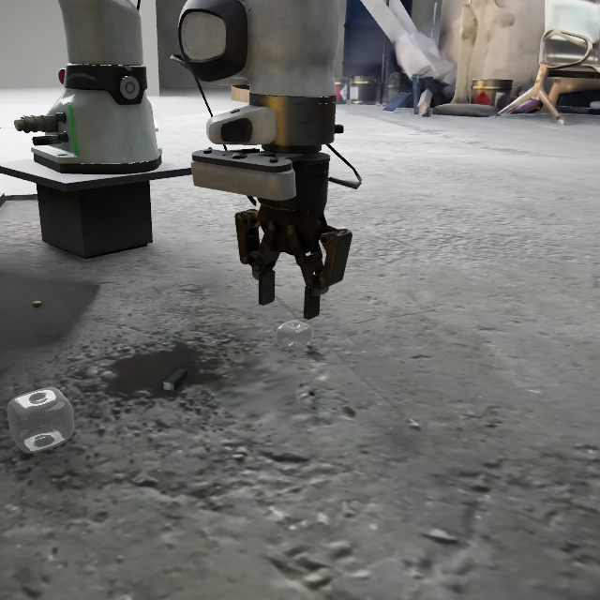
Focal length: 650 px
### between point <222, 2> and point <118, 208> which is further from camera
point <118, 208>

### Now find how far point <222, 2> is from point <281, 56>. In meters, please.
0.084

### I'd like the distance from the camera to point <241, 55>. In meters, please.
0.627

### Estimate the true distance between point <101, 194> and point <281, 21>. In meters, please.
0.516

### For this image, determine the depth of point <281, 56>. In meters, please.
0.606

